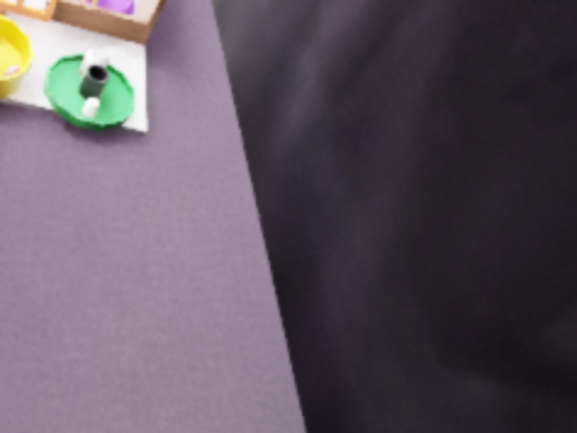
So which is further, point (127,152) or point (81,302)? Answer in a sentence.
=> Point (127,152) is deeper.
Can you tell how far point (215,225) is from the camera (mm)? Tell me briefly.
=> Maybe 660 millimetres.
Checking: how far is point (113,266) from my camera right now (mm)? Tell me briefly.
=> Close to 590 millimetres.
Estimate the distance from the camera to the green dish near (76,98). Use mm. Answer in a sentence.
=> I'd estimate 654 millimetres.
